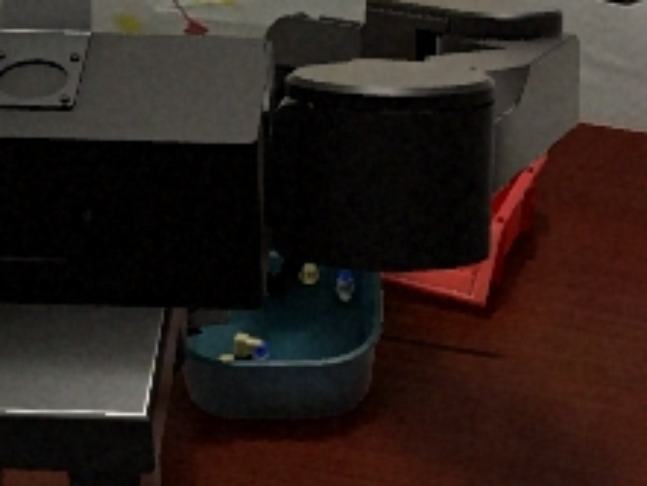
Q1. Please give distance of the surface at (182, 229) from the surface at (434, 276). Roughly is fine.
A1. 0.7 metres

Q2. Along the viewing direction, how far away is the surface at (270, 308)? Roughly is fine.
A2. 2.2 metres

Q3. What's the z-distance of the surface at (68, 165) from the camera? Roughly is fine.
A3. 1.5 metres

